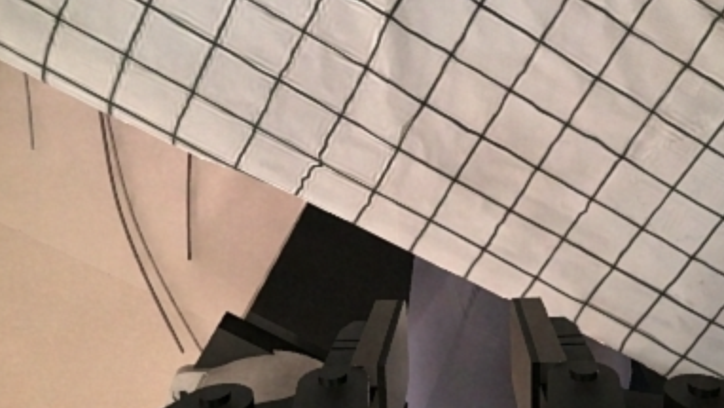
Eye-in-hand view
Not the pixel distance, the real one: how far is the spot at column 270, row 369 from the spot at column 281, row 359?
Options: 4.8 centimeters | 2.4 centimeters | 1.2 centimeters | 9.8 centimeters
1.2 centimeters
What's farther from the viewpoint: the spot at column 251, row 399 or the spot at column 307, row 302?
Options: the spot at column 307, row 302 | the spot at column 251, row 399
the spot at column 307, row 302
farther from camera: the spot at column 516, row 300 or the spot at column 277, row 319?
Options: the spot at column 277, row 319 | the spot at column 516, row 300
the spot at column 277, row 319
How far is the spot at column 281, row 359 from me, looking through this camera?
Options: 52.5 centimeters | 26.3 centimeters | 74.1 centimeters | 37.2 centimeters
52.5 centimeters
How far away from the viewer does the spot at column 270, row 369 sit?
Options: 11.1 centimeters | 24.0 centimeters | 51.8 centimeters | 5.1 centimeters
51.8 centimeters
